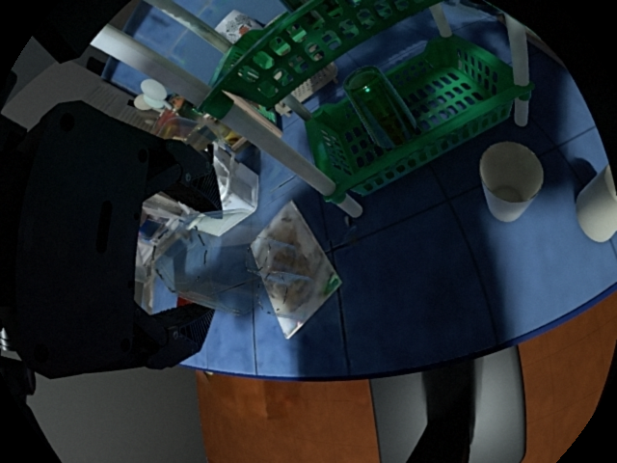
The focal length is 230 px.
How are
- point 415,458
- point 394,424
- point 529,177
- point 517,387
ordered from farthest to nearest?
point 394,424 > point 517,387 > point 415,458 > point 529,177

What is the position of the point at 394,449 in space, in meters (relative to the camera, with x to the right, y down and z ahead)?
(0.328, 0.829, 0.565)

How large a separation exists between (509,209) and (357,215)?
227 millimetres

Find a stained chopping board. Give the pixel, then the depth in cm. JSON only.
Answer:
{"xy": [291, 233], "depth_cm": 44.2}

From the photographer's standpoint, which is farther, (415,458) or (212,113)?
(415,458)

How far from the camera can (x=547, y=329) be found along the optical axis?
14.5 cm

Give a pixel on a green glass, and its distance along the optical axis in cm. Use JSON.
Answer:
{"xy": [399, 127], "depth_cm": 30.1}

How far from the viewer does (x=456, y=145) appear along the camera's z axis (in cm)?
26.7

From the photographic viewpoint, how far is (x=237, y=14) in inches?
14.61

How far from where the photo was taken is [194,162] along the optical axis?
12.6 cm

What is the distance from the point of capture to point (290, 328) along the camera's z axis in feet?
1.210

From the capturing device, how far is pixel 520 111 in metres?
0.200

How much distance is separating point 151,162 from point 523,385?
999 mm

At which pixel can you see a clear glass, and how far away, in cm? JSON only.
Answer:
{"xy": [222, 258], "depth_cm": 20.1}

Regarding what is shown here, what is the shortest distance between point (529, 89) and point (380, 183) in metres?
0.263

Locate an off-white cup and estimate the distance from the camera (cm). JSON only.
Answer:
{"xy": [508, 162], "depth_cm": 19.3}

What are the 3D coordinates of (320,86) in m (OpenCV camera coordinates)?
(0.032, -0.385, 0.537)

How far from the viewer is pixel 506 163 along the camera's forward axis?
0.196m

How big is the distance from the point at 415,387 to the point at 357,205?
0.729 m

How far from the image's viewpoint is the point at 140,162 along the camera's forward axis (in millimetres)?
67

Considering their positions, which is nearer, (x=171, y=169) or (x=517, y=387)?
(x=171, y=169)
